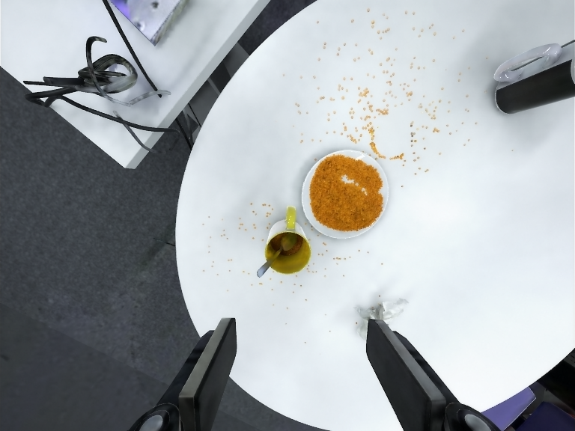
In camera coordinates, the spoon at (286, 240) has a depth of 0.37 m.
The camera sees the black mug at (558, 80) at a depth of 0.28 m.
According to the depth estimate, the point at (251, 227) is 0.39 m from the camera.
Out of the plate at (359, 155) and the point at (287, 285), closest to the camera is the plate at (359, 155).
